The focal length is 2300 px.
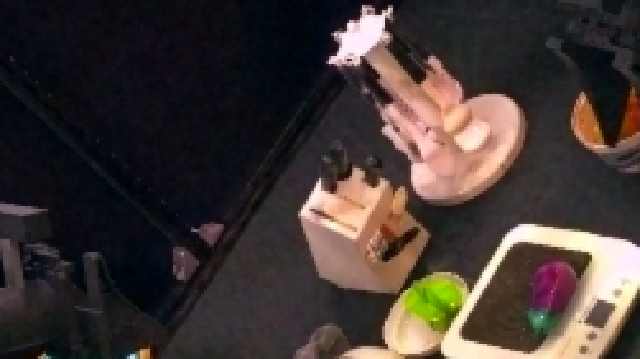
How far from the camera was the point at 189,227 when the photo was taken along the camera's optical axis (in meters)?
2.530

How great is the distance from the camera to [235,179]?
2588 millimetres

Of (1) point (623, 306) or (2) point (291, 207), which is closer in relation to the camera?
(1) point (623, 306)

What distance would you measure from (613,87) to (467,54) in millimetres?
472

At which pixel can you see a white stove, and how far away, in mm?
[580,342], 2079 mm

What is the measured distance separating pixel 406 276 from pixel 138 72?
0.387 m

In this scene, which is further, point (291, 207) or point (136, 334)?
point (291, 207)

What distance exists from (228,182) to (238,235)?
62mm

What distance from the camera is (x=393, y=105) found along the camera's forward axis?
7.598ft

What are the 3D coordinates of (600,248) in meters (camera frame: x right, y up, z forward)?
(0.258, -0.064, 2.137)

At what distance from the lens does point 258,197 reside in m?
2.588

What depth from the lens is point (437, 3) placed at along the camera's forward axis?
8.601ft

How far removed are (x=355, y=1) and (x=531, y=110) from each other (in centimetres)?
34.8

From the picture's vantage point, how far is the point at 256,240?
100.36 inches

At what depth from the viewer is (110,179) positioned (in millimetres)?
2478

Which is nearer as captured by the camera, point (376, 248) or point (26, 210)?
point (26, 210)

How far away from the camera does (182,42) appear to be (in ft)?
8.265

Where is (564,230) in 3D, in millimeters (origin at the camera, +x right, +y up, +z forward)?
(230, -48, 2184)

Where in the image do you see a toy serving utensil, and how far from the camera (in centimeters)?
(434,159), 235.4 centimeters
